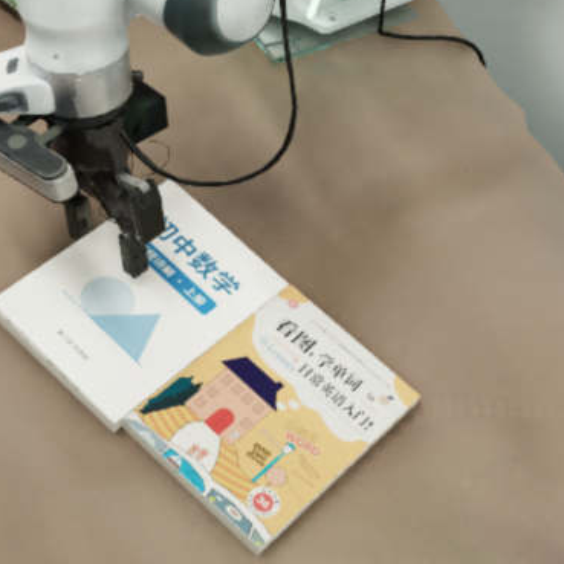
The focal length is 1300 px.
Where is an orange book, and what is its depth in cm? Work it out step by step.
Position in the image: (277, 444)
Opposite edges: (210, 348), (336, 479)
Apparent size = √((336 - 210)² + (479 - 348)²) = 182 px
Real size ≈ 17.5 cm
Depth = focal length × real size / apparent size = 1300 × 17.5 / 182 = 125.0 cm
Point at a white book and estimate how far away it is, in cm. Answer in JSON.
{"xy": [75, 307], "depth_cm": 123.1}
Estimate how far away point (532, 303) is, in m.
1.370
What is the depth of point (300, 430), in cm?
120.5
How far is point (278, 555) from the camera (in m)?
1.142
